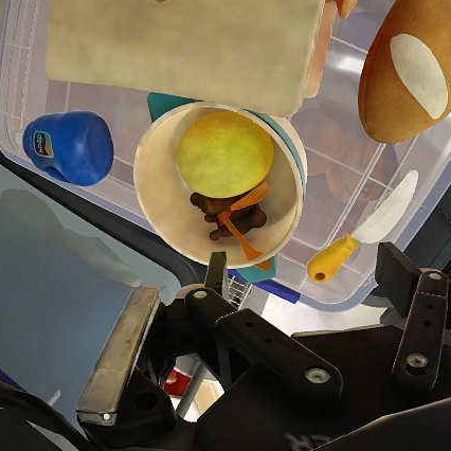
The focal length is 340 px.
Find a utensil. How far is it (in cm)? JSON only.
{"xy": [386, 217], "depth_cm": 25.7}
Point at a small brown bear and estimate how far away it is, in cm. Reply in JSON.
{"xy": [235, 220], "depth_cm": 26.9}
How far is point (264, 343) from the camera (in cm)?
8.4
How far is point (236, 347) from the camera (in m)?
0.09
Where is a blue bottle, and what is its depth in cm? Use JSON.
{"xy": [65, 141], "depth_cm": 25.1}
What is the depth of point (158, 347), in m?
0.11
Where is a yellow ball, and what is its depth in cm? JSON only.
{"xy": [215, 168], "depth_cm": 20.9}
